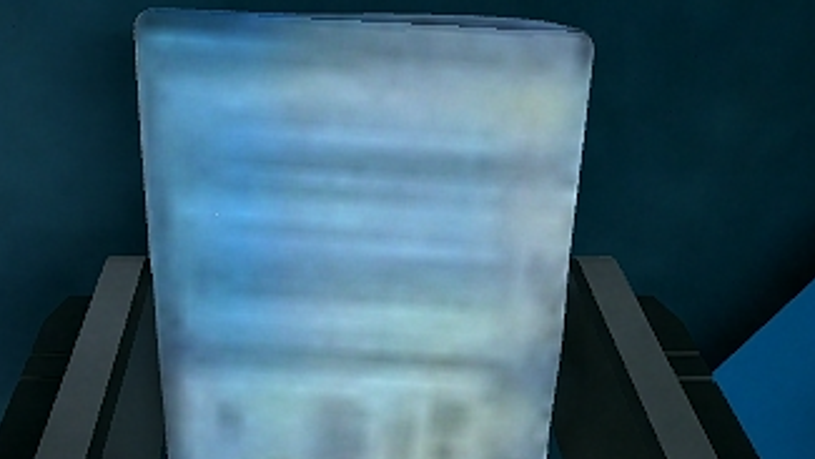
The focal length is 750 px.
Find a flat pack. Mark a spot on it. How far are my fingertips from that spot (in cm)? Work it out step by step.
Where the fingertips would meet: at (358, 320), depth ≈ 10.5 cm
Flat pack: at (294, 272), depth ≈ 9.6 cm
Ahead = object depth − fingertip depth = 9.6 − 10.5 = -0.9 cm
Right of the fingertips ≈ -0.9 cm
Down from the fingertips ≈ -0.7 cm
Total distance = √(ahead² + right² + down²) = √((-0.9)² + (-0.9)² + (-0.7)²) = 1.5 cm
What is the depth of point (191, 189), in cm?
9.2
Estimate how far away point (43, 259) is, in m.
0.132
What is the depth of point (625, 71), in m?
0.122
